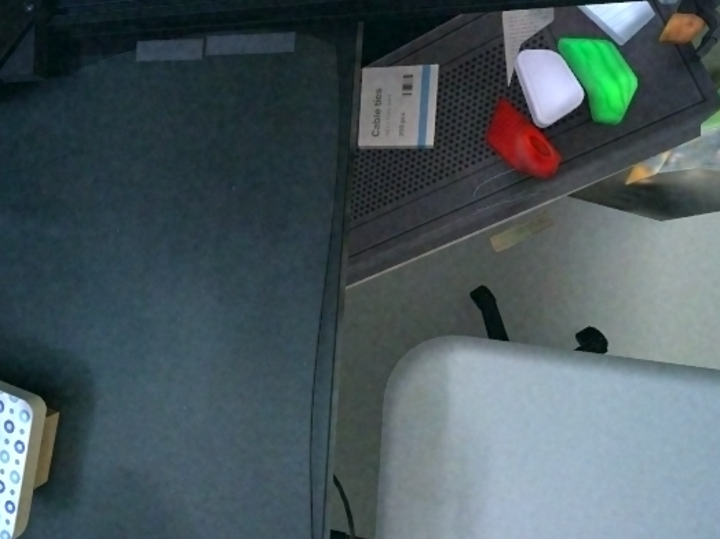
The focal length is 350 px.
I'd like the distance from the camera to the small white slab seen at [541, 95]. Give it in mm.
339 mm
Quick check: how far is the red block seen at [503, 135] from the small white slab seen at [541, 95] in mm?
48 mm
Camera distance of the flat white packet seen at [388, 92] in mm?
361 mm
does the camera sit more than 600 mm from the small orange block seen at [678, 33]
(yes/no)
no
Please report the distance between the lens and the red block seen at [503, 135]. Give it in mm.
347 mm
